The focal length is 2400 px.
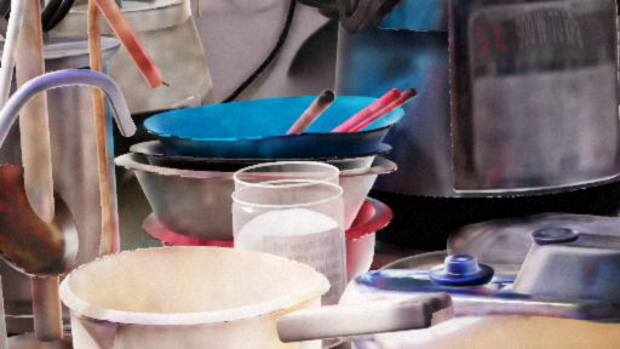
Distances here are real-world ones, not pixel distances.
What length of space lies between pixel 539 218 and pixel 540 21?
0.565ft

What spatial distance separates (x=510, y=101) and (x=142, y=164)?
0.316 metres

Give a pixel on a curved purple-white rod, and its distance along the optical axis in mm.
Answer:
[17,97], 1538 mm

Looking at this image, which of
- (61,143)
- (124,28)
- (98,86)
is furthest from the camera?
(61,143)

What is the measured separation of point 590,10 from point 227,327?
1.827 feet

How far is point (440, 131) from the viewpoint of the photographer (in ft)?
6.721

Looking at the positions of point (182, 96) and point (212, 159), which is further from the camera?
point (182, 96)

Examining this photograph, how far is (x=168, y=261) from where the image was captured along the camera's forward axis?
177.5 centimetres

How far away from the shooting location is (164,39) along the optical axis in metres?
2.138

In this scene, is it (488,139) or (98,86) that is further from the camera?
(488,139)

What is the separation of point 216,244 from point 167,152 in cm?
10.1

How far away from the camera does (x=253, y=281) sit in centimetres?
177.1

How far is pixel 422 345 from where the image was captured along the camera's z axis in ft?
5.525

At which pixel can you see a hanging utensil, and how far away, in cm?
(34, 250), 175.2 cm

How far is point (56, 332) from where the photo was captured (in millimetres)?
1796

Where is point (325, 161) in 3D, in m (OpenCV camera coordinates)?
(0.012, -0.010, 1.931)

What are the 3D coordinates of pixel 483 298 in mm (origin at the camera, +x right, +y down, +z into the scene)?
(124, 89, 1717)

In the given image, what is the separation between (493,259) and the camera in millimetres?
2045

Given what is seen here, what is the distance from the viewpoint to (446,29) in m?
2.018
